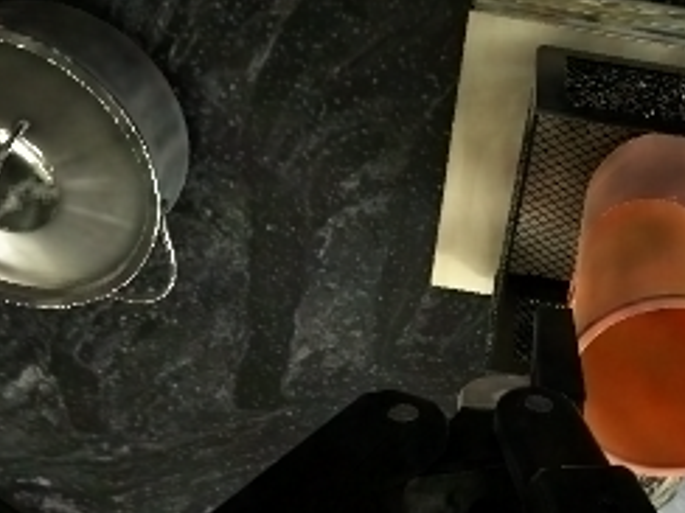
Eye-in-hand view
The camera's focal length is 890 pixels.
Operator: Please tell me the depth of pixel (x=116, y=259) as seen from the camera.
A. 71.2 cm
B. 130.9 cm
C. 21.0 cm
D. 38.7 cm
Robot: D
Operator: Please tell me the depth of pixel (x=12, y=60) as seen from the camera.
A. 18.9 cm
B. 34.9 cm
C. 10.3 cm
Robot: B
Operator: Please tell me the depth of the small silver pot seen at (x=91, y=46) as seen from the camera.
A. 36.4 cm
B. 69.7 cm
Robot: A
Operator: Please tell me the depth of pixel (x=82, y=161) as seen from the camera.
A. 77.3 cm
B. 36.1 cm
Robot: B
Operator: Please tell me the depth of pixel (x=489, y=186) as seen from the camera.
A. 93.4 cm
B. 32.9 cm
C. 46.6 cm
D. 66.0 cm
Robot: B
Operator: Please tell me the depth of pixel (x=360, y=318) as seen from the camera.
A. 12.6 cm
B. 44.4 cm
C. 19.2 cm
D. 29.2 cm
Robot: B
